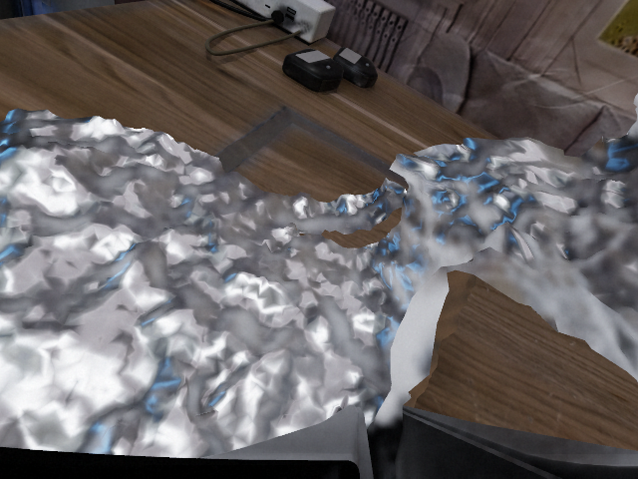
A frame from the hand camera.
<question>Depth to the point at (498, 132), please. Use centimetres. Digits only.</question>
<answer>58.0</answer>
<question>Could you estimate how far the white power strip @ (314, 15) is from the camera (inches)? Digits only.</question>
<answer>20.0</answer>
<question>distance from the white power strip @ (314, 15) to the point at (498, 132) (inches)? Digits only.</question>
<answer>13.0</answer>
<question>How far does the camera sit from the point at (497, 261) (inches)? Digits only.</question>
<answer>2.4</answer>
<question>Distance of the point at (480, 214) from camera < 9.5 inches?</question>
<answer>Yes</answer>
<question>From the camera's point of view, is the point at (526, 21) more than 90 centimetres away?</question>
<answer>No</answer>
